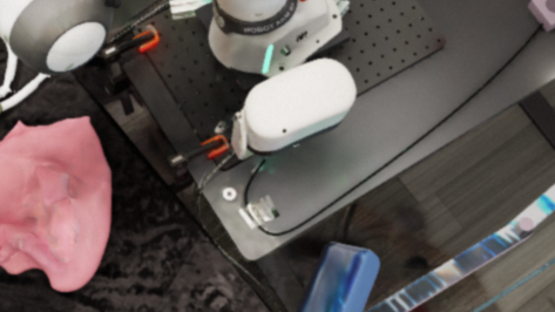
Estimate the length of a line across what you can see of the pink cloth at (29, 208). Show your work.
Actual size ≈ 22.5 cm
Edges: (29, 126), (29, 269)
Size in pixels = 269 − 126 = 143 px
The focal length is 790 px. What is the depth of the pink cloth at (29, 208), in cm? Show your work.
Distance = focal length × actual size ÷ size in pixels = 790 × 22.5 ÷ 143 = 124.3 cm
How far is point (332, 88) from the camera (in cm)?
110.0
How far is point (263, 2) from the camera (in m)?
1.117
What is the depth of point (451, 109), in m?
1.337
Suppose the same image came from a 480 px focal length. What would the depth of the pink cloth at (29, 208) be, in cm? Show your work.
Distance = focal length × actual size ÷ size in pixels = 480 × 22.5 ÷ 143 = 75.5 cm
